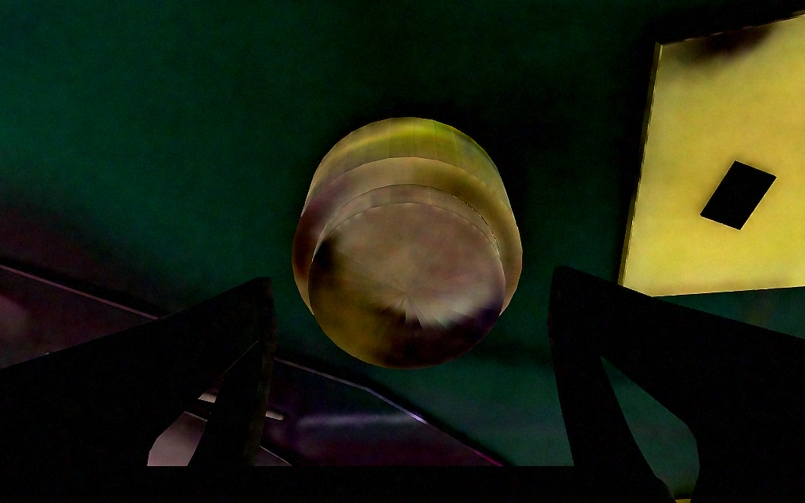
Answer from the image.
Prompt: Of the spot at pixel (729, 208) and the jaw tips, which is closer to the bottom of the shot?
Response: The jaw tips are nearer the bottom of the shot than the spot at pixel (729, 208).

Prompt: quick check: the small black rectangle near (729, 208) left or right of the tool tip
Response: My answer: right.

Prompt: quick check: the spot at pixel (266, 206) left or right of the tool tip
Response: My answer: left.

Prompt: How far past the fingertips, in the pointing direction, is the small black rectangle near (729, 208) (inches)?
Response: The small black rectangle near (729, 208): 1.3 inches.

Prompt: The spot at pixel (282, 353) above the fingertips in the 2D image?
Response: No.

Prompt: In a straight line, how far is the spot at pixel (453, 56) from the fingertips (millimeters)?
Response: 56 millimeters away.

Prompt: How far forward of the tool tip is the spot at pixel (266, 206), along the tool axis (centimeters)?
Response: 3.9 centimeters in the pointing direction.

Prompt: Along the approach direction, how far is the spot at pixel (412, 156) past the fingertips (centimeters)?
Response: 1.3 centimeters or so.

